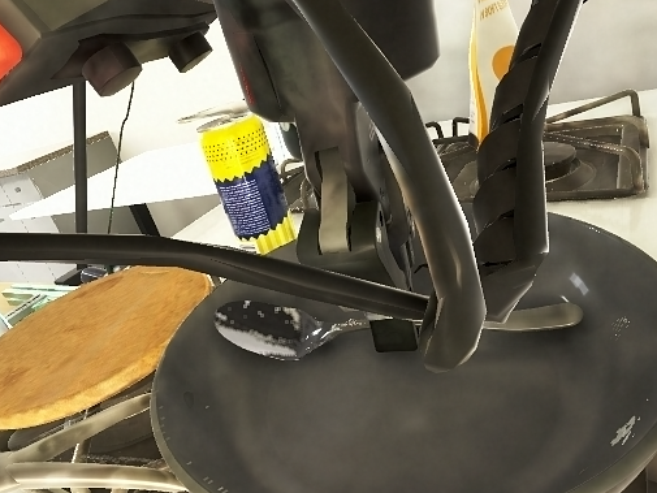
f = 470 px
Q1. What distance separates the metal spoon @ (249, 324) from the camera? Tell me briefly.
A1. Somewhere near 254mm.

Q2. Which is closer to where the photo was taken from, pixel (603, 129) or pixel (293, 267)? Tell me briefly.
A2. Should be pixel (293, 267).

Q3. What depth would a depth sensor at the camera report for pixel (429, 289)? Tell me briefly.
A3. About 274mm.

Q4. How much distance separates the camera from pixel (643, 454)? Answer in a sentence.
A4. I'd estimate 117mm.

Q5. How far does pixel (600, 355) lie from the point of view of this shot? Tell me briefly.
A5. About 193mm from the camera.

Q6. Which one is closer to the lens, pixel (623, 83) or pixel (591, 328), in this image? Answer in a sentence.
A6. Pixel (591, 328) is closest.

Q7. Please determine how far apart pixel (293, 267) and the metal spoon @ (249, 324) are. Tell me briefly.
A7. Roughly 174mm in a straight line.

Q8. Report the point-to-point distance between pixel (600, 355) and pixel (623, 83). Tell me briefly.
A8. Close to 584mm.

